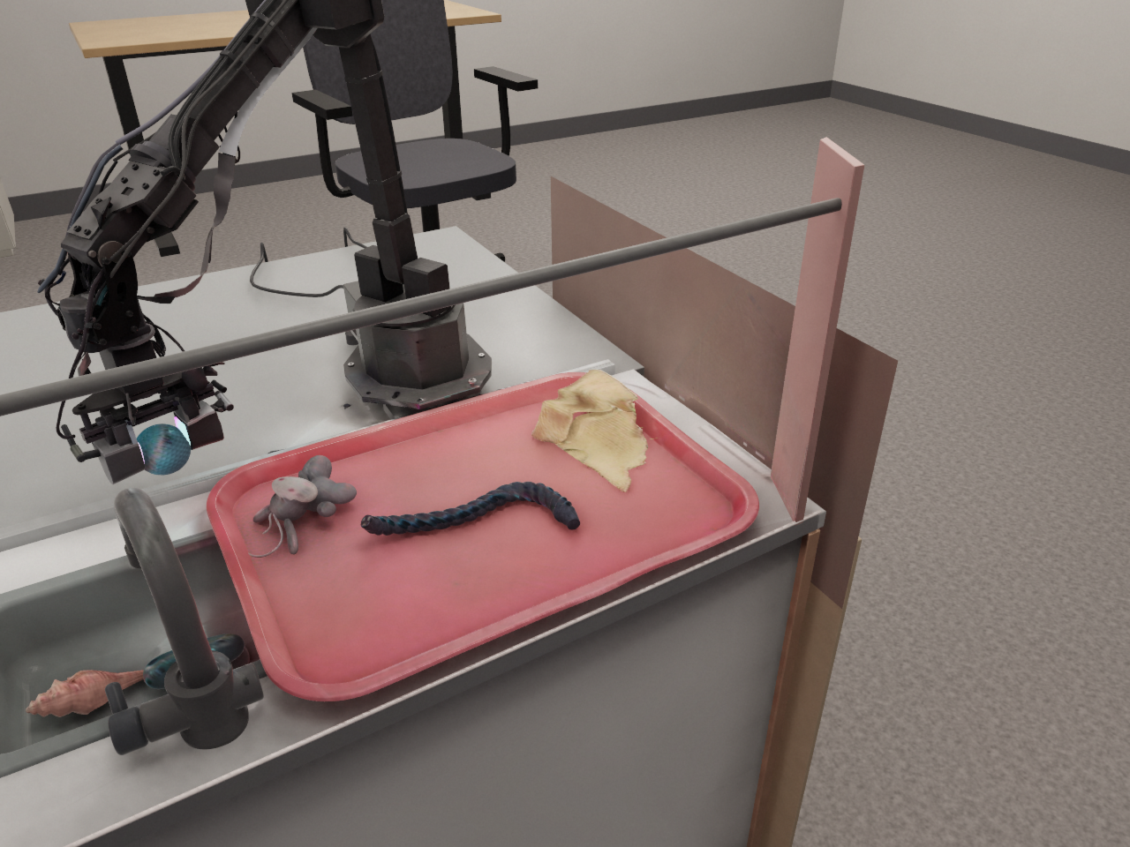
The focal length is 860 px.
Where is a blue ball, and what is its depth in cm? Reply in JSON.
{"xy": [160, 453], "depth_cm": 67.5}
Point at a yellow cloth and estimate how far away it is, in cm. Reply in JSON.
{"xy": [606, 443], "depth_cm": 81.1}
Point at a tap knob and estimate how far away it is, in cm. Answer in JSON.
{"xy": [122, 723], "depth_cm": 52.1}
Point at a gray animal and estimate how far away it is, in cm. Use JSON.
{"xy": [284, 508], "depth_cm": 69.6}
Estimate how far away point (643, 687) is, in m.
0.738
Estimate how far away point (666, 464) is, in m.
0.789
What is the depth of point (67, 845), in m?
0.485
